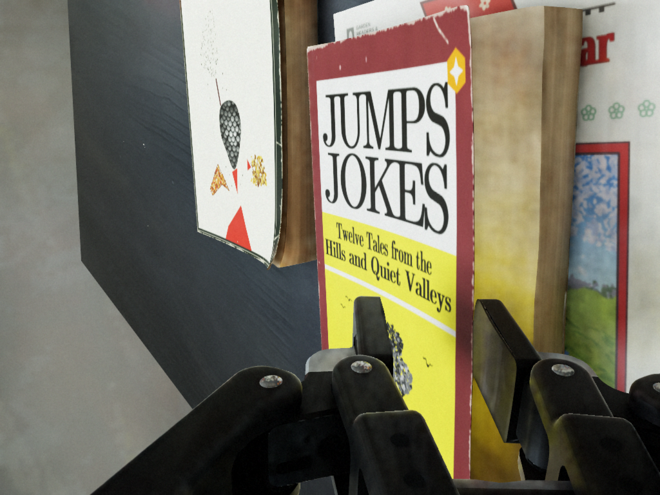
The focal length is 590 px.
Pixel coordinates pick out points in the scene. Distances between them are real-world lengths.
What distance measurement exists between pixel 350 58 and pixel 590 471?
0.505 ft

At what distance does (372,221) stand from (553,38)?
3.17 inches

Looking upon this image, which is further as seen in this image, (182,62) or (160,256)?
(160,256)

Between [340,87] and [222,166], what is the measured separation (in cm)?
12.6

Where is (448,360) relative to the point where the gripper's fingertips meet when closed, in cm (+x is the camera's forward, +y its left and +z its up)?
(0.2, -0.8, -1.0)

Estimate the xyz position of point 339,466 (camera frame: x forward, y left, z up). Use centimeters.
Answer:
(12.1, -0.2, -4.5)

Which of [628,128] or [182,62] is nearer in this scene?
[628,128]

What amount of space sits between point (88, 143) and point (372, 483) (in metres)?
0.53

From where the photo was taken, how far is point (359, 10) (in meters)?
0.23

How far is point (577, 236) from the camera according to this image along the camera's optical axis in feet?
0.56

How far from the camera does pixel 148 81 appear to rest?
16.49 inches

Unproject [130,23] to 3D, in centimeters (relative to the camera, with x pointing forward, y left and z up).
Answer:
(42.6, 14.3, 16.0)

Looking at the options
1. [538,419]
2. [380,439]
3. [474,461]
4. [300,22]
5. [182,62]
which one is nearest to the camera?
[380,439]

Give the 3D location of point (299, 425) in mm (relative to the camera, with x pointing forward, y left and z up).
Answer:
(114, 6, -34)

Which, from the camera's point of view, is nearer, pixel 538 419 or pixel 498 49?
pixel 538 419

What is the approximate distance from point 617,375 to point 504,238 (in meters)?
0.05

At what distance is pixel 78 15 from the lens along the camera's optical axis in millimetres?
508

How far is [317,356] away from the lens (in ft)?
0.45

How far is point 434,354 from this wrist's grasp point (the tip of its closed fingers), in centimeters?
1.4

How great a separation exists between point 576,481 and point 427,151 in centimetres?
10.0

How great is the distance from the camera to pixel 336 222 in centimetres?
22.9

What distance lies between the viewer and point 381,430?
9.5cm

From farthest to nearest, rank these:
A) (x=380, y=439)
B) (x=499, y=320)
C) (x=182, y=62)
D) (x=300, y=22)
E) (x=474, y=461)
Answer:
(x=182, y=62) > (x=300, y=22) > (x=474, y=461) > (x=499, y=320) > (x=380, y=439)

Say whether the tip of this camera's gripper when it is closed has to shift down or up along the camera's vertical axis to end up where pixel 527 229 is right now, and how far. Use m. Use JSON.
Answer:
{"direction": "up", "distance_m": 0.028}

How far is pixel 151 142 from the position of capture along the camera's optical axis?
43.4 centimetres

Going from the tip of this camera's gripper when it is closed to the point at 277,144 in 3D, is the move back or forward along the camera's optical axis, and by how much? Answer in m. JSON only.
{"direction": "forward", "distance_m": 0.099}

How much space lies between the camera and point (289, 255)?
0.28 meters
